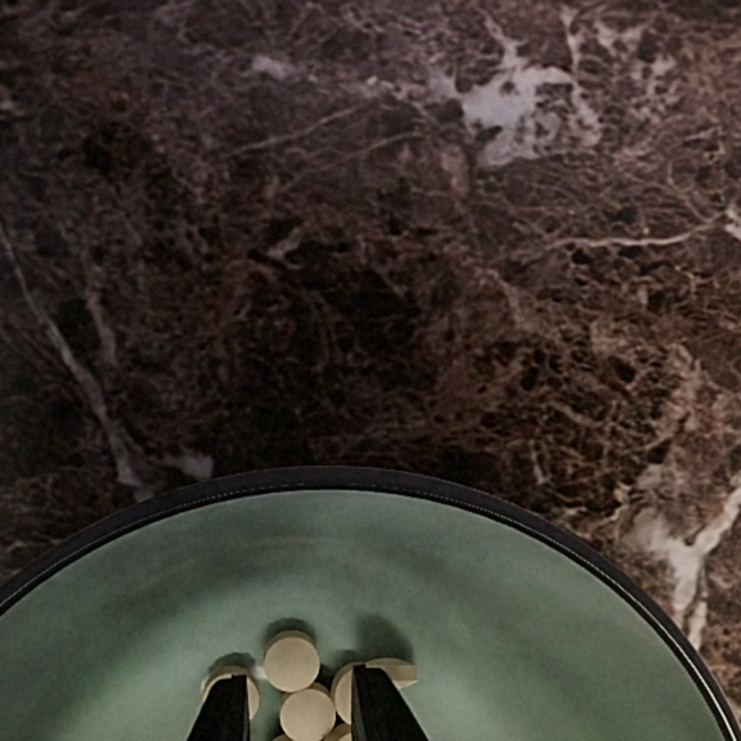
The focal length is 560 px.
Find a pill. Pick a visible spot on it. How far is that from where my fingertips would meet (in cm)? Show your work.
Where the fingertips would meet: at (298, 704), depth: about 9.2 cm
Pill: at (295, 656), depth: about 11.8 cm
Ahead = object depth - fingertip depth = 11.8 - 9.2 = 2.6 cm
Right of the fingertips: about 0.0 cm
Down from the fingertips: about 0.5 cm
Distance = sqrt(ahead^2 + right^2 + down^2) = sqrt(2.6^2 + 0.0^2 + 0.5^2) = 2.6 cm
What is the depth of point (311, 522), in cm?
10.0
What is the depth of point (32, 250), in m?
0.128
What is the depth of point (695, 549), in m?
0.139
